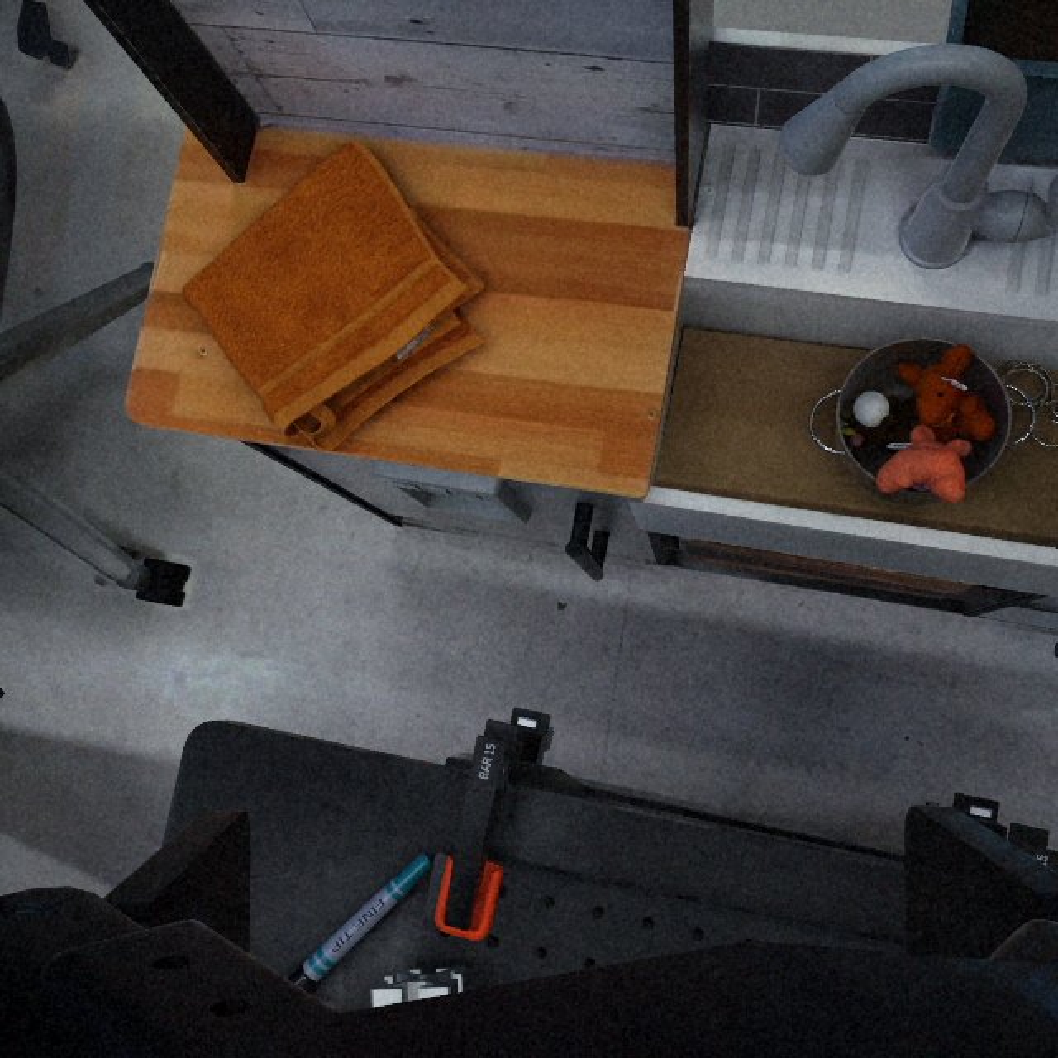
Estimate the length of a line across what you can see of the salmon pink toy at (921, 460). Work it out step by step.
Actual span ≈ 4.6 cm
Endpoints: (891, 456), (963, 467)
Span in the image = sqrt((963 - 891)^2 + (467 - 456)^2) = 73 px
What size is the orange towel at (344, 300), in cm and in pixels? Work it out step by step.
Actual span ≈ 17.4 cm
Endpoints: (247, 386), (429, 228)
Span in the image = sqrt((429 - 247)^2 + (386 - 228)^2) = 241 px
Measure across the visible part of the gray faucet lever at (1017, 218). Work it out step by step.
Actual span ≈ 3.4 cm
Endpoints: (1010, 190), (1024, 242)
Span in the image = sqrt((1024 - 1010)^2 + (242 - 190)^2) = 54 px
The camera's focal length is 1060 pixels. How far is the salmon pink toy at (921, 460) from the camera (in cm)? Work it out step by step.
Distance from the camera = focal length * actual span / span in the image = 1060 * 4.6 / 73 = 66.8 cm
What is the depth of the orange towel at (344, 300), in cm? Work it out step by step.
Distance from the camera = focal length * actual span / span in the image = 1060 * 17.4 / 241 = 76.5 cm
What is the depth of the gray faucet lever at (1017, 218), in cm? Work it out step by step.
Distance from the camera = focal length * actual span / span in the image = 1060 * 3.4 / 54 = 66.7 cm
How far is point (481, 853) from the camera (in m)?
0.53
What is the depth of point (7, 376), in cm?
133.0
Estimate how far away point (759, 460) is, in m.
0.82
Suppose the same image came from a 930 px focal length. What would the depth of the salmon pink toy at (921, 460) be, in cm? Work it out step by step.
Distance from the camera = focal length * actual span / span in the image = 930 * 4.6 / 73 = 58.6 cm
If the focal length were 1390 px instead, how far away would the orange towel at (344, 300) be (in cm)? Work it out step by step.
Distance from the camera = focal length * actual span / span in the image = 1390 * 17.4 / 241 = 100.4 cm
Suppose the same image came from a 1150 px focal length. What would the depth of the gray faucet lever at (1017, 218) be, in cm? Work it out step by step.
Distance from the camera = focal length * actual span / span in the image = 1150 * 3.4 / 54 = 72.4 cm
